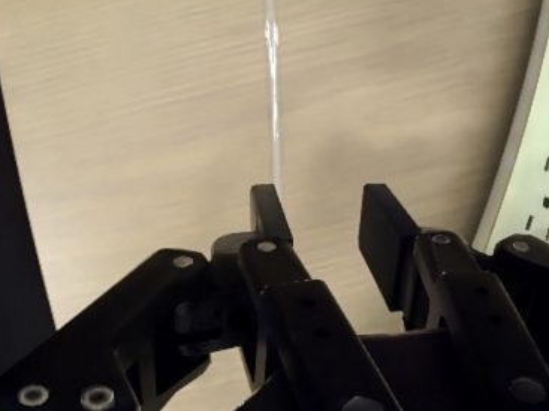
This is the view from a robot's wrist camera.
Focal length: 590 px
distant one of the spot at <174, 342>, the clear straw located at <274, 73>:
The clear straw located at <274, 73>.
camera range gap the spot at <473, 186> over the spot at <383, 277>:
0.132 meters.
point-to-point distance the spot at <337, 23>–the clear straw located at <274, 73>:
0.044 meters.
the spot at <174, 342> to the spot at <94, 199> straight line:
0.159 meters.
real distance the spot at <383, 277> to the spot at <108, 88>:
0.169 meters.
the spot at <337, 23> depth:
0.275 meters.
